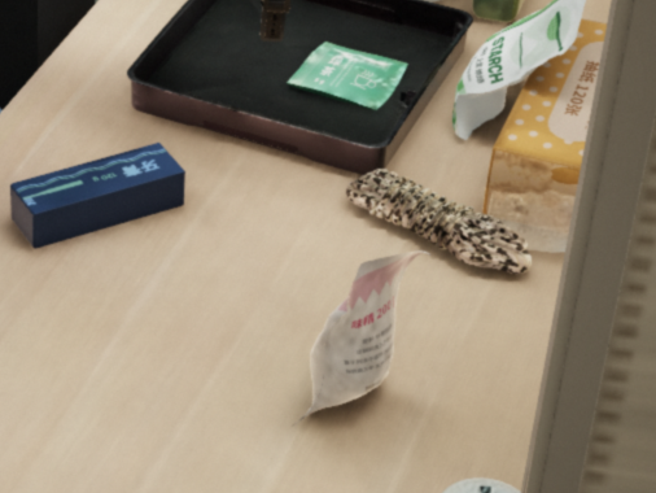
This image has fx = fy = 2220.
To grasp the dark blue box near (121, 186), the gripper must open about 0.06 meters.
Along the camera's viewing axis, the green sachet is 2.23 meters out.
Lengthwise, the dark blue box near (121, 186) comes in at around 0.16 meters.
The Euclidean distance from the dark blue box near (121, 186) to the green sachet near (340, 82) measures 0.31 meters.
